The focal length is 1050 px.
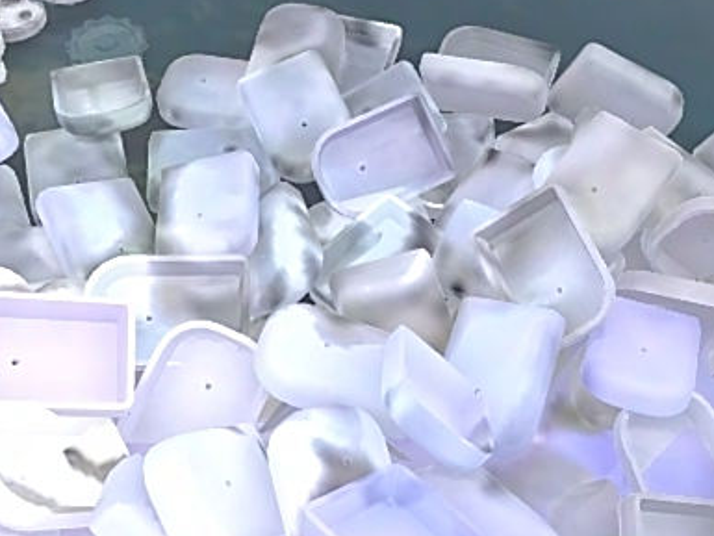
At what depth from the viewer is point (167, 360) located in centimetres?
20.6

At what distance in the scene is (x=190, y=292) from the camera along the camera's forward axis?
0.712 ft

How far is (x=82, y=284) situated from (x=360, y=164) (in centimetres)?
7.0

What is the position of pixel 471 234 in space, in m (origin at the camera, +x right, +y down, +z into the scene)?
(0.024, -0.007, 0.221)

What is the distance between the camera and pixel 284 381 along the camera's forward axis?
0.194m

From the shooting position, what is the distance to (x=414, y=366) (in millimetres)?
203

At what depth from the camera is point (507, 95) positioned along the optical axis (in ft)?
0.836

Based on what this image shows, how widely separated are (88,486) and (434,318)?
74mm

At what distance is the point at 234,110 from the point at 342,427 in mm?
109

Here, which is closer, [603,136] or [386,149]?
[603,136]

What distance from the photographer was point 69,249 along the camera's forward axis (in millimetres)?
233

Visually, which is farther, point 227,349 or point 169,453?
point 227,349

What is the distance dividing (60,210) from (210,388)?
0.059 m

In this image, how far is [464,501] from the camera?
0.594 feet

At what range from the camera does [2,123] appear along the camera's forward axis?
0.849 feet

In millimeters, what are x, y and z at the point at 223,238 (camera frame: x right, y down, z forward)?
(-28, -6, 230)
